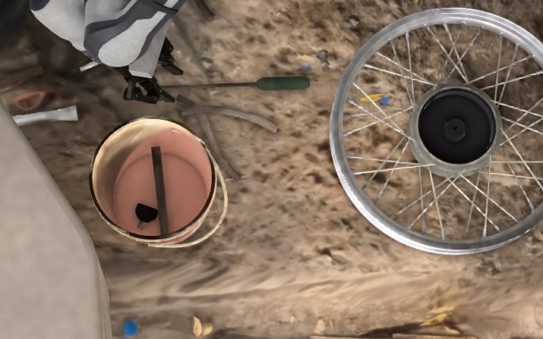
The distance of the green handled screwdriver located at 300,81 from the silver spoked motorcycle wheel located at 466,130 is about 1.0 feet.
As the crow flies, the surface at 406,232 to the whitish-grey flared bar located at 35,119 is 2.2 feet.
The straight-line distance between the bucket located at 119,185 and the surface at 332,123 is 1.3 feet.
